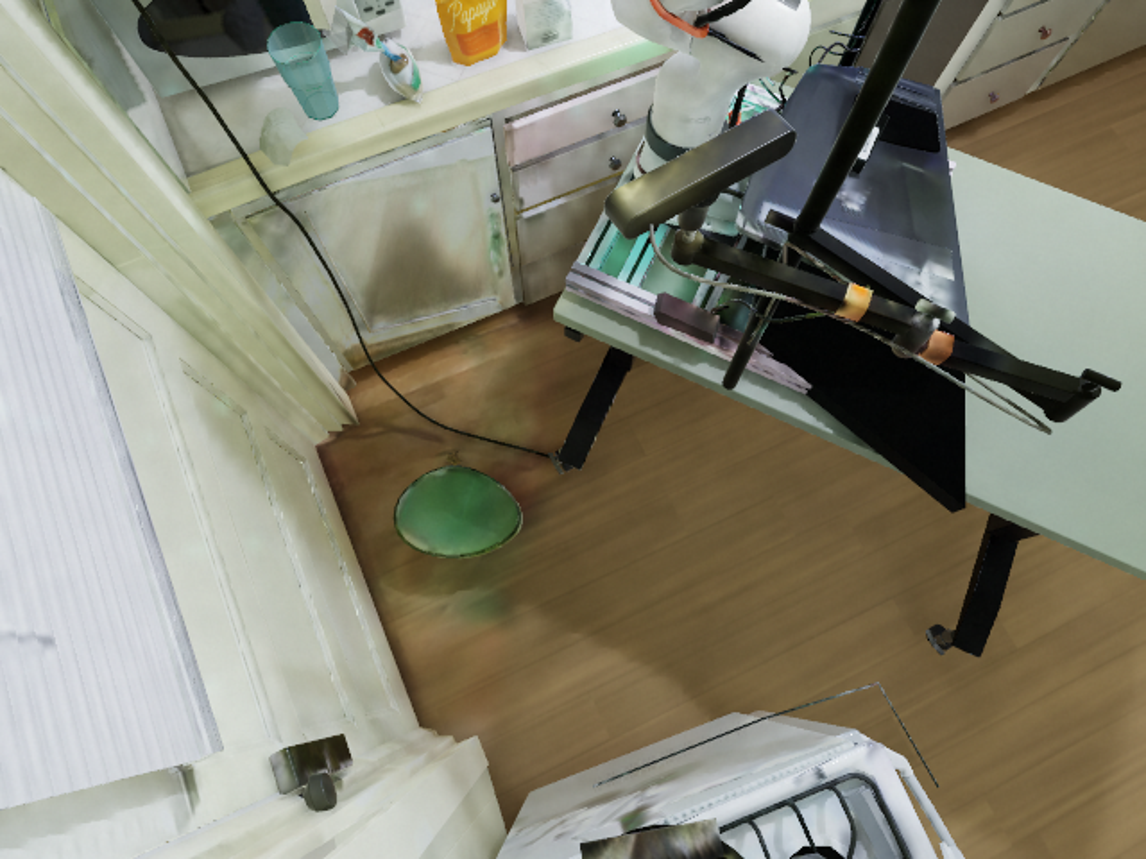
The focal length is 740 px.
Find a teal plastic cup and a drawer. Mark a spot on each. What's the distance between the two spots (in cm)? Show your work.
Teal plastic cup: pixel (310, 90), depth: about 123.0 cm
Drawer: pixel (985, 86), depth: about 214.7 cm
Gap across the image: about 169.1 cm
Depth gap = 214.7 - 123.0 = 91.7 cm
Total distance = sqrt(gap across the image^2 + depth gap^2) = sqrt(169.1^2 + 91.7^2) = 192.4 cm
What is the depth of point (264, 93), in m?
1.321
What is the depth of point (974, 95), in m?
2.168
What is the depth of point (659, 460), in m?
2.073
